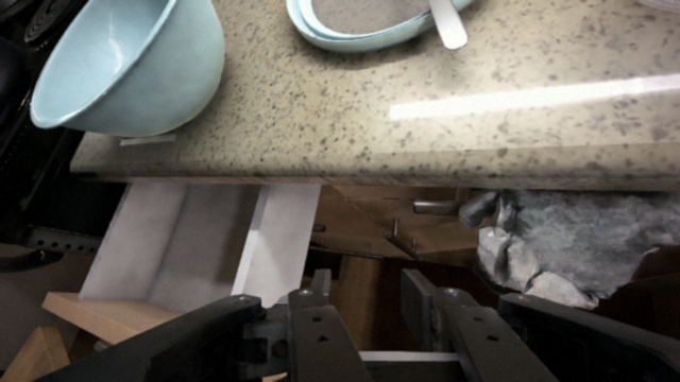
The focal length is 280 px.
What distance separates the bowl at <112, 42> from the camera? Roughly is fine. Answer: ~0.29 m
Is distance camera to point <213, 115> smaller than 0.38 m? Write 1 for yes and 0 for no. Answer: 1
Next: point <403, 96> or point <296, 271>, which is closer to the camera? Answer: point <403, 96>
